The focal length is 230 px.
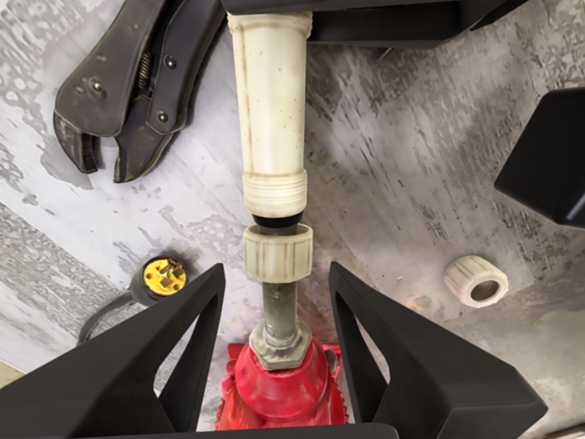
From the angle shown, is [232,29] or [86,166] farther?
[86,166]

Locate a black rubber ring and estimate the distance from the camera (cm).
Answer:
(275, 222), 10.4 cm

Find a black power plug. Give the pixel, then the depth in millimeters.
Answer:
[154, 284], 173 millimeters

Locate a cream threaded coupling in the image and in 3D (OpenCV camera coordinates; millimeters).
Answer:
(276, 157), at (-7, -25, 91)

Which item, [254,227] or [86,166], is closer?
[254,227]

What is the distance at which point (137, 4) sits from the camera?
0.388ft

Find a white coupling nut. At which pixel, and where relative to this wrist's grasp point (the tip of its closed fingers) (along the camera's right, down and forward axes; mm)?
(274,266), offset (-1, -4, -6)

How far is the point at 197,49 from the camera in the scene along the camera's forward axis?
12.8cm

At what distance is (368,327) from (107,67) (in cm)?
18.7

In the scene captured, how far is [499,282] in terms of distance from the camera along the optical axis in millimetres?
181

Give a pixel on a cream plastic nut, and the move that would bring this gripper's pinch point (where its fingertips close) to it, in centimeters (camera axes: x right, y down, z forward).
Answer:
[464,282], offset (14.8, 2.4, 6.8)

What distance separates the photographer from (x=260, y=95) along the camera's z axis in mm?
82

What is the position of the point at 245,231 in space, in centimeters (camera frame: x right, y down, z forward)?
(-2.5, 0.6, 11.9)

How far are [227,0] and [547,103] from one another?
0.119 meters

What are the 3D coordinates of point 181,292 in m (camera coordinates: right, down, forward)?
(-0.038, 0.025, 0.078)

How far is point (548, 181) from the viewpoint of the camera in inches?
3.05

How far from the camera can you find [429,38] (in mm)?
89

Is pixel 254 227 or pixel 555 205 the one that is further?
pixel 254 227

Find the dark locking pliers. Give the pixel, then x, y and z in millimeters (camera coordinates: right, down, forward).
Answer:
[121, 73], at (-99, -85, 131)

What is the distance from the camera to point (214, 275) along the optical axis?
9.7 centimetres

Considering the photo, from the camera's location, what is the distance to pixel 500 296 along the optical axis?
18.6 cm

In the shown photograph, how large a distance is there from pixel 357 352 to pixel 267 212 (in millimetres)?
69

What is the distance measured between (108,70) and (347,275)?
0.173 metres
